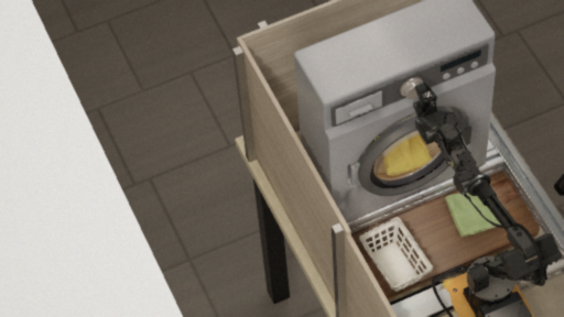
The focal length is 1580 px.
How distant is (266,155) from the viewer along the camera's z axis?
3.630 m

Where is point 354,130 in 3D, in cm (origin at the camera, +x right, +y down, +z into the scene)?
(14.5, -5.6, 316.9)

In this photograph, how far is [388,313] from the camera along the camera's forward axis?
3065 mm

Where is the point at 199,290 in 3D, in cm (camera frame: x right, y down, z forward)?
(-22.9, 36.7, 441.0)

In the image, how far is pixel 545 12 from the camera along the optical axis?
16.043 feet

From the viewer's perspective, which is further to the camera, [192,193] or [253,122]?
[192,193]

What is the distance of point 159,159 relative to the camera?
15.296 ft

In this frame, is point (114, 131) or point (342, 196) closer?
point (342, 196)

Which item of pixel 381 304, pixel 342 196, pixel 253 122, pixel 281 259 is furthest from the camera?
pixel 281 259

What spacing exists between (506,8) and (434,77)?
70.93 inches

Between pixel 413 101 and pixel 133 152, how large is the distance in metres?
1.649

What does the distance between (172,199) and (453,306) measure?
1500 mm

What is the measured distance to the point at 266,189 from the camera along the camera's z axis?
3711 millimetres

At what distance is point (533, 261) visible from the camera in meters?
2.919

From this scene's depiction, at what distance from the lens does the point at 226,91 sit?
4785 mm

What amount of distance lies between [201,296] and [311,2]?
3.565 feet

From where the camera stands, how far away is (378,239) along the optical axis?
134.92 inches
